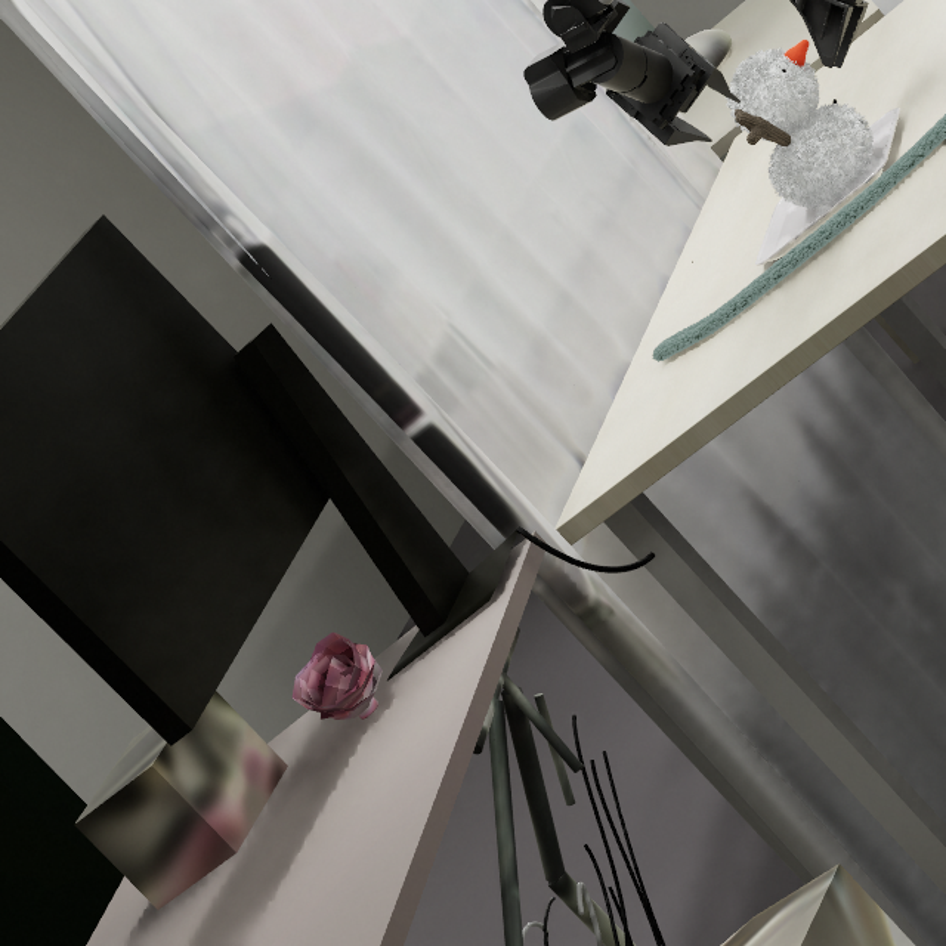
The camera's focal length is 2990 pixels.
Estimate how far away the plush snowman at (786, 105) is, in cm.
352.2
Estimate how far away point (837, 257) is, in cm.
322.7
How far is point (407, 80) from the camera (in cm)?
371.4
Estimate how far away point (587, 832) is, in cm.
492.2
